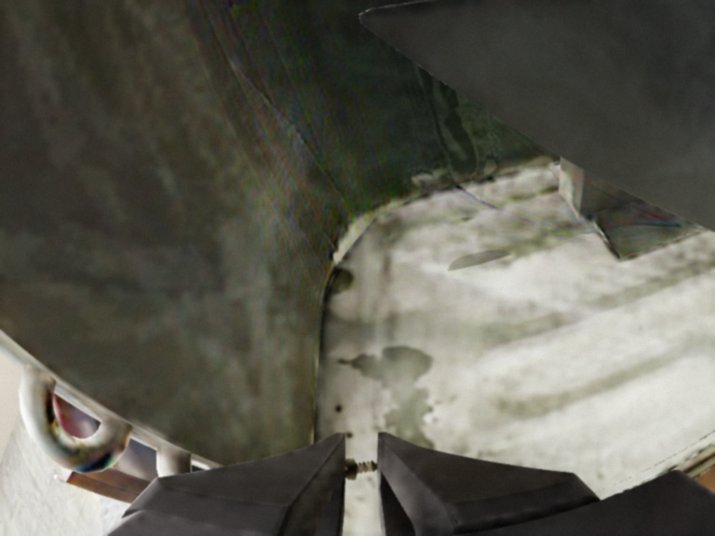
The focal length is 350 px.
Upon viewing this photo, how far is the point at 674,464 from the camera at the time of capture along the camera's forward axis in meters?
0.081

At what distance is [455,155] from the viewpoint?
0.222m

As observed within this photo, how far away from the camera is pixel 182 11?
97 mm

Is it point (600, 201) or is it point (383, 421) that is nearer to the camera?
point (383, 421)

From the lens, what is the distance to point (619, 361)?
12.1 centimetres

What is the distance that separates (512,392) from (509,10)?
0.140 metres

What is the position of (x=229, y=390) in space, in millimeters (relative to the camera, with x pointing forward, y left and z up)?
(95, 38, -37)

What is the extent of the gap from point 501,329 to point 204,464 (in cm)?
13.8

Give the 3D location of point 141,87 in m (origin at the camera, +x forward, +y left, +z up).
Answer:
(0.077, 0.062, 0.052)

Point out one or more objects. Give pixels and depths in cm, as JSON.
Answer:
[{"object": "loose screw", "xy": [366, 467], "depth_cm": 9.6}]

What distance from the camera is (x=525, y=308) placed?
15.8 centimetres

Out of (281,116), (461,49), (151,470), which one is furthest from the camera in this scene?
(151,470)

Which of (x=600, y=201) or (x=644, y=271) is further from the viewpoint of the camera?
(x=600, y=201)

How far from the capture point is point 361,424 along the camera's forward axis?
0.470 ft

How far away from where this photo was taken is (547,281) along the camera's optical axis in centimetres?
16.1

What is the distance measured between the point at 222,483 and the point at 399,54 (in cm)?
20.7

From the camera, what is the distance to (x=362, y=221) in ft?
0.754
